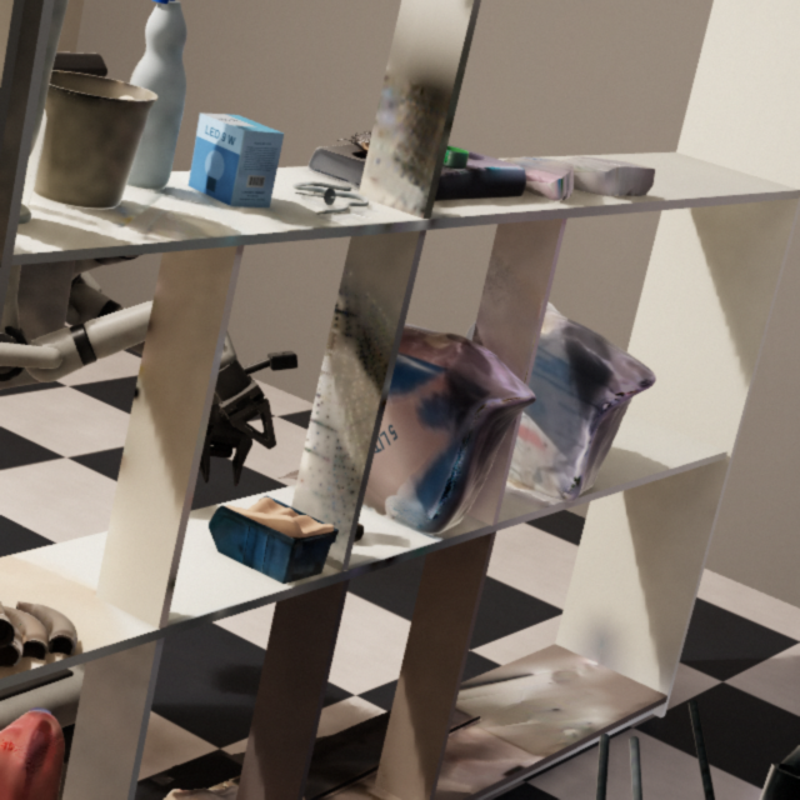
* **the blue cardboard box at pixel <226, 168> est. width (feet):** 0.4
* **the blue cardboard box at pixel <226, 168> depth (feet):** 9.2
